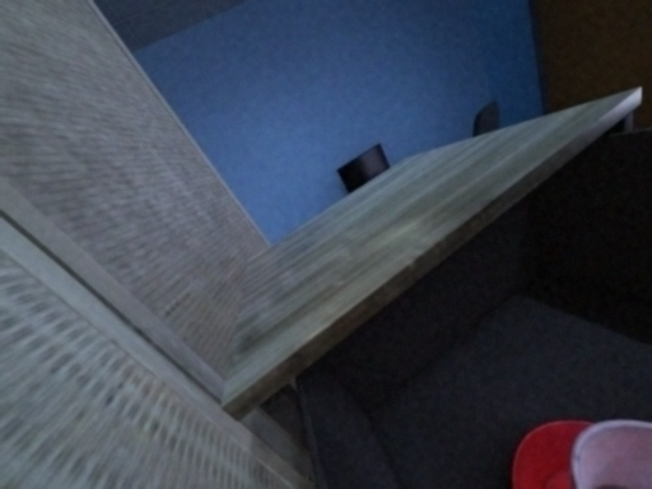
From where this photo was taken, how far away is the spot at 457,418? Roughly is fine. Say it as you would aloud. Twenty-two centimetres.
What is the distance between the camera and the spot at 644,175? Roughly is fine. Say it as you would aloud. Eighteen centimetres.
Estimate the true distance between the spot at 641,288 and the spot at 415,338. Roughly is fine. Say it as you would aloud. Twenty-five centimetres.
At what distance from the camera does the spot at 641,288 appear? Roughly is fine. Say it as you would aloud. Twenty-two centimetres.
